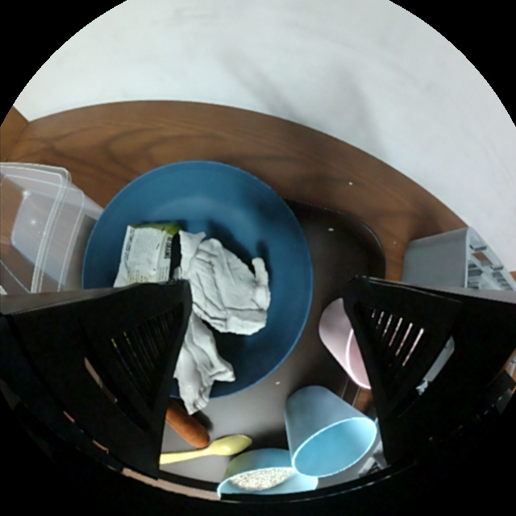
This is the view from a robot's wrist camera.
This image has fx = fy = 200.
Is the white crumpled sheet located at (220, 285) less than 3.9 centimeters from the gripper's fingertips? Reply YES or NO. NO
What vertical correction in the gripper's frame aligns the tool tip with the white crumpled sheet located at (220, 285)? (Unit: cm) In the gripper's own frame, the vertical correction needed to align with the white crumpled sheet located at (220, 285) is 3.2 centimeters down.
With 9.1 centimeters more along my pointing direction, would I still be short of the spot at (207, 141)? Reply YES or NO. YES
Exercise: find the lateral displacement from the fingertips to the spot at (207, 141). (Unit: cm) The left/right gap between the gripper fingers and the spot at (207, 141) measures 7.0 centimeters to the left.
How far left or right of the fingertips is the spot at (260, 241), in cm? The TCP must translate sideways to align with the spot at (260, 241), by 0.5 centimeters to the left.
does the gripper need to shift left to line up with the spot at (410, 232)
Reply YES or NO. NO
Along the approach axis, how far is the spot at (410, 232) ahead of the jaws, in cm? The gripper's remaining advance to be level with the spot at (410, 232) is 15.2 centimeters.
